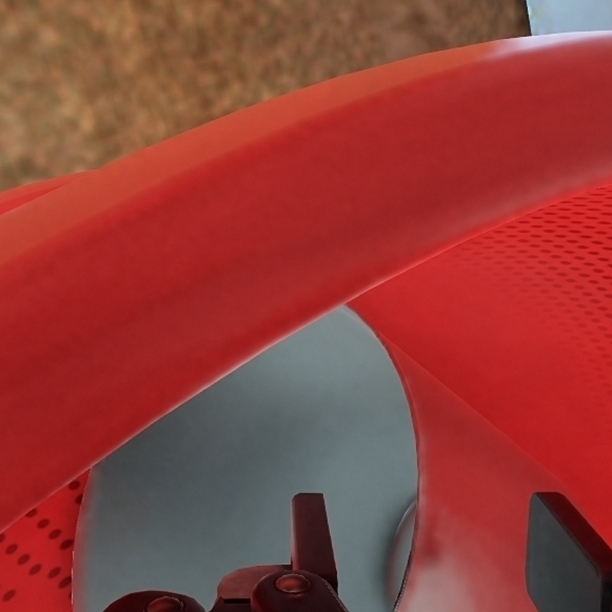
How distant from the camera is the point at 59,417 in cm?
4.6

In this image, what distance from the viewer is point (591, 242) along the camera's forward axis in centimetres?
18.5

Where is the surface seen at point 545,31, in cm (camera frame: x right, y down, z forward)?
(11.8, -13.5, 39.9)

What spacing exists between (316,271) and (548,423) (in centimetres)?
24.8

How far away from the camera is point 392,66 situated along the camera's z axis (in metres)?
0.070

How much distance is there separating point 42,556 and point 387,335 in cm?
12.2

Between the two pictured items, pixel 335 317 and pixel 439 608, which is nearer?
pixel 439 608

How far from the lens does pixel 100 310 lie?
0.046 m

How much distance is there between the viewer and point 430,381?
0.625ft

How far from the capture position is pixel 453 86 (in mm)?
61

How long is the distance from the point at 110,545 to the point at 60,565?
1.8 centimetres

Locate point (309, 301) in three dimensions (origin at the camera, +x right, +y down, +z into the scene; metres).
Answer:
(0.000, 0.000, 0.055)

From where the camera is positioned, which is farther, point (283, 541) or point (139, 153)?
point (283, 541)

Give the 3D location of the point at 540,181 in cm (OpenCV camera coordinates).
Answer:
(1.9, -1.0, 6.6)

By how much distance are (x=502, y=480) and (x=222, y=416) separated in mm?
90

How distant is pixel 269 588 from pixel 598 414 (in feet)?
0.608

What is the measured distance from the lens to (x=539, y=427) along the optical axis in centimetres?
28.6

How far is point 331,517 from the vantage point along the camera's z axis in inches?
11.20

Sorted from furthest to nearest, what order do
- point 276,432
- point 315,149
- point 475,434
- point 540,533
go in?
point 276,432, point 475,434, point 540,533, point 315,149

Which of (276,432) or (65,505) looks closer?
(65,505)

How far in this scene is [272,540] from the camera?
0.877 feet

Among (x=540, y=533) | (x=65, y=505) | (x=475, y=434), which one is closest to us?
(x=540, y=533)
